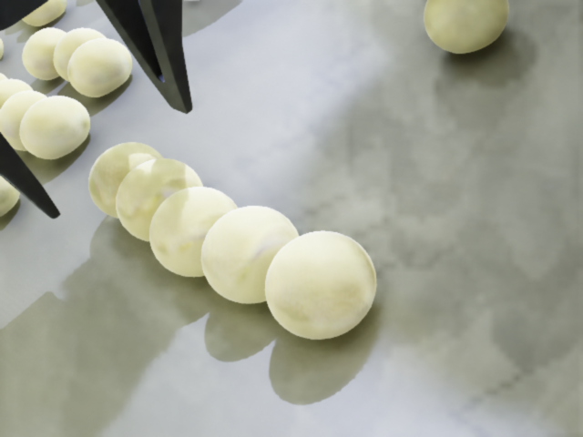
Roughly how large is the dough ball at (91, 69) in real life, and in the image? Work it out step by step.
Physical size ≈ 3.4 cm
Edge pixels: (70, 81), (128, 51)
Size in the image = √((128 - 70)² + (81 - 51)²) = 65 px
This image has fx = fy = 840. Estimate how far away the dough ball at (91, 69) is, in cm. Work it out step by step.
Distance from the camera = focal length × physical size / size in the image = 840 × 3.4 / 65 = 43.9 cm
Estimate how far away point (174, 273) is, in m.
0.301
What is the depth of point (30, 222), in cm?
37.5
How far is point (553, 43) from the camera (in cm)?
31.1
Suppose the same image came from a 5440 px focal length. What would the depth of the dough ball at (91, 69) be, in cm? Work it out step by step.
Distance from the camera = focal length × physical size / size in the image = 5440 × 3.4 / 65 = 284.6 cm
